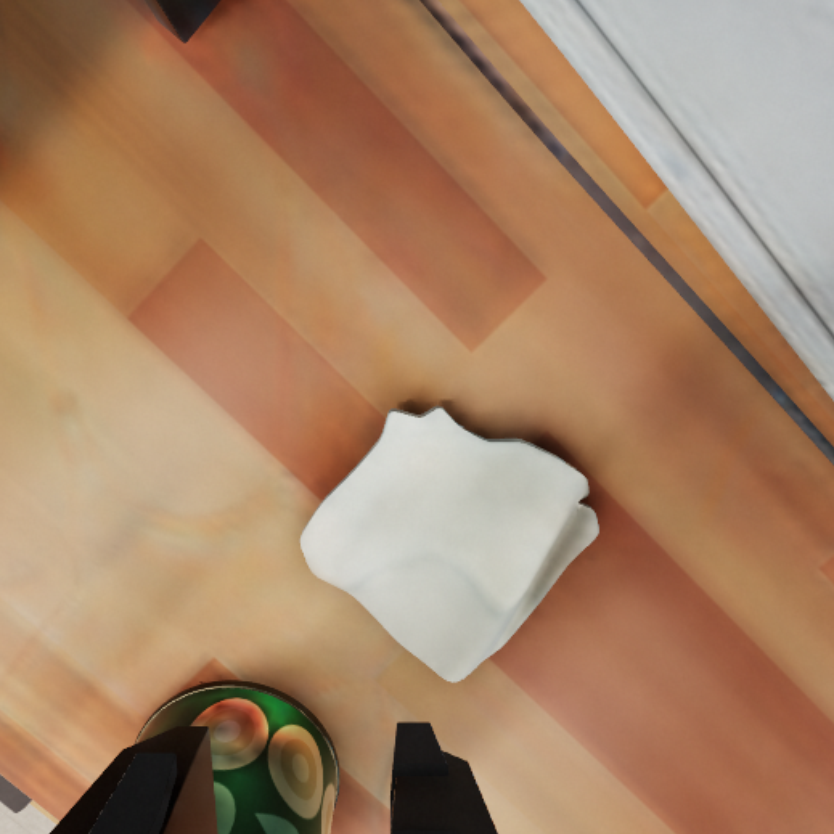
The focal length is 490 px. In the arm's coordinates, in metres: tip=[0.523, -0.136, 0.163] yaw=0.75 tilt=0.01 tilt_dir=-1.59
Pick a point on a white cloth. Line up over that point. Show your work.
White cloth: at (460, 529)
Spot straight below the gripper: (352, 569)
Error right in the picture ≈ 0.030 m
Error up in the picture ≈ 0.012 m
Picture right, in the arm's axes = (cos(yaw), sin(yaw)) = (cos(0.75), sin(0.75)) = (0.732, 0.682)
Picture up, in the arm's axes = (-sin(yaw), cos(yaw)) = (-0.682, 0.732)
Move = error right × picture right + error up × picture up = 0.030 × (0.732, 0.682) + 0.012 × (-0.682, 0.732) = (0.014, 0.029) m
Goal = tip + move = (0.523, -0.136) + (0.014, 0.029) = (0.537, -0.107) m
Distance to move = √(0.014² + 0.029²) = 0.032 m
Lined up before the move (within 0.02 m)? 0.032 ≥ 0.02, so no
